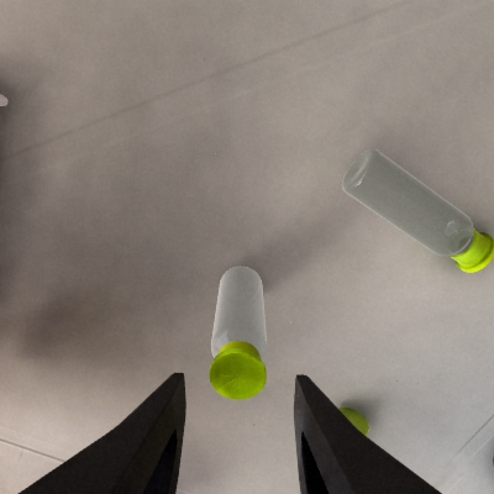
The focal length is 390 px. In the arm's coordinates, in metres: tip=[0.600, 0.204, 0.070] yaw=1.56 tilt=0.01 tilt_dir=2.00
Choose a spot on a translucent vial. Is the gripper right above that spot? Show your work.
Translucent vial: pixel (466, 245)
Spot straight below the gripper: (240, 374)
Error right in the picture ≈ 0.086 m
Error up in the picture ≈ 0.026 m
Picture right, in the arm's axes = (cos(yaw), sin(yaw)) = (cos(1.56), sin(1.56)) = (0.011, 1.000)
Picture up, in the arm's axes = (-sin(yaw), cos(yaw)) = (-1.000, 0.011)
Move = error right × picture right + error up × picture up = 0.086 × (0.011, 1.000) + 0.026 × (-1.000, 0.011) = (-0.025, 0.086) m
New position = tip + move = (0.600, 0.204) + (-0.025, 0.086) = (0.575, 0.290) m
Distance to move = √((-0.025)² + 0.086²) = 0.090 m
Lined up (within 0.02 m)? 0.090 ≥ 0.02, so no
